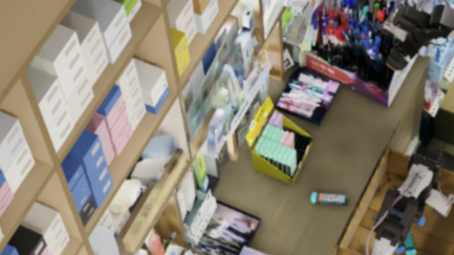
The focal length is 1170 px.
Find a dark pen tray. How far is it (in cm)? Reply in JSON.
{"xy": [215, 224], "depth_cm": 353.6}
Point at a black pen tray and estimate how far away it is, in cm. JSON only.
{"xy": [297, 107], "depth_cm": 374.7}
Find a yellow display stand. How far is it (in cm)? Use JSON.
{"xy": [260, 164], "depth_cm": 359.3}
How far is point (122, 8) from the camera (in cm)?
254.0
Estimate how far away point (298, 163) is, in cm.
364.9
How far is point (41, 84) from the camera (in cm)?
234.7
